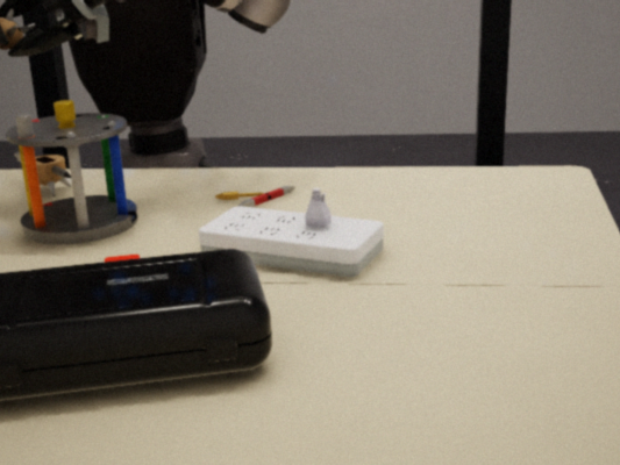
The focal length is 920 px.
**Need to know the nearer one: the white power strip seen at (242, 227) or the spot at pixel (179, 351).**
the spot at pixel (179, 351)

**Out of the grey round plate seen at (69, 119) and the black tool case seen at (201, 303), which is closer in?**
the black tool case

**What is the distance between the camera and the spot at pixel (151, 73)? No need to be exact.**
1.38 m

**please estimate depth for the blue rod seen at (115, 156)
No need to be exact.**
1.04 m

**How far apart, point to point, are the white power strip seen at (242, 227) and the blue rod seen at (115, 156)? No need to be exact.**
0.19 m

